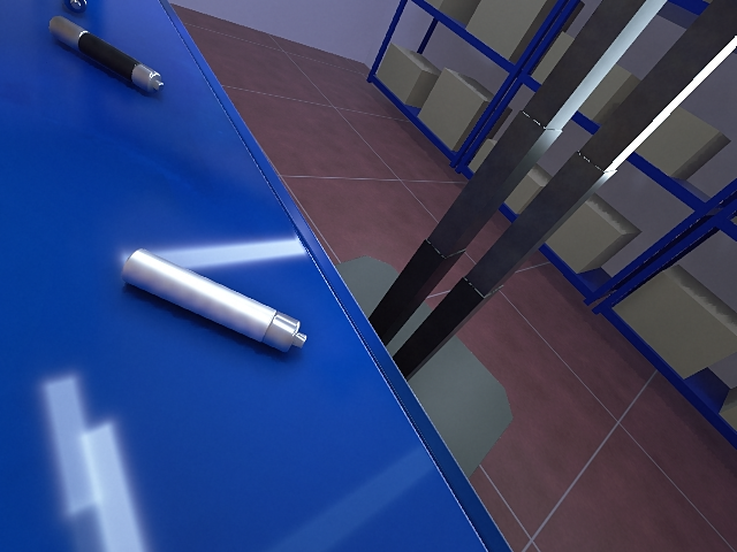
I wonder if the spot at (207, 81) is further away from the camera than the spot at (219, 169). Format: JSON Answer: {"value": true}
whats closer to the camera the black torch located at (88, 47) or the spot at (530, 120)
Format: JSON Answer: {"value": "black torch located at (88, 47)"}
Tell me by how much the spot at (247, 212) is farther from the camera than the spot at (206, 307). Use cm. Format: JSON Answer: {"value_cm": 6}
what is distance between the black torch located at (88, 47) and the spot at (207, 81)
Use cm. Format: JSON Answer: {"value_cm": 7}
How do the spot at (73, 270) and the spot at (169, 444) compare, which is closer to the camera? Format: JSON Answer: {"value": "spot at (169, 444)"}
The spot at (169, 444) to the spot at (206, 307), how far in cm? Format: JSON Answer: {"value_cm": 4}
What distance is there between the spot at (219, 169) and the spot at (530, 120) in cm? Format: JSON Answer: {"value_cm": 46}
